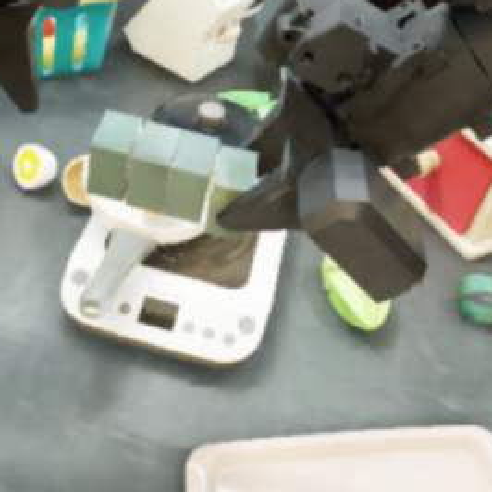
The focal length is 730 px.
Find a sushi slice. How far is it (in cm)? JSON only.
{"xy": [189, 206], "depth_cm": 40.4}
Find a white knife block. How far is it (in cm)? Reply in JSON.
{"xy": [195, 8], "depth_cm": 74.4}
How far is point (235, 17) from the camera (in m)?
0.790
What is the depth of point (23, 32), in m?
0.432
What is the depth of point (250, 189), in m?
0.378
